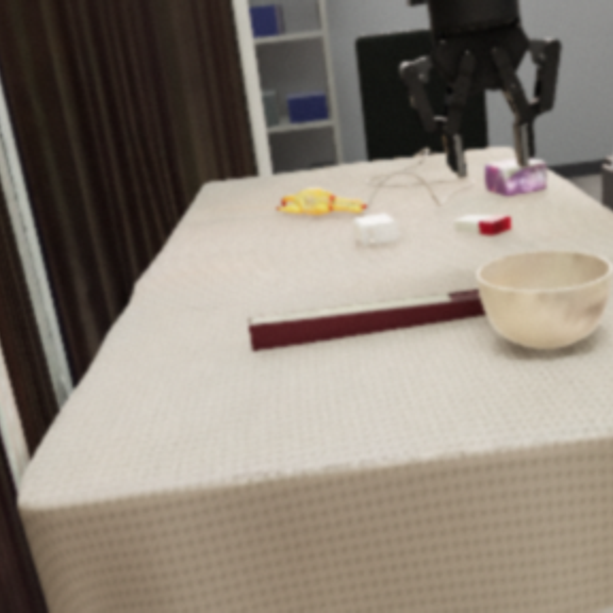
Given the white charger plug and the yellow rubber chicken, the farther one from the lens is the yellow rubber chicken.
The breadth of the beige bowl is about 10.5 cm.
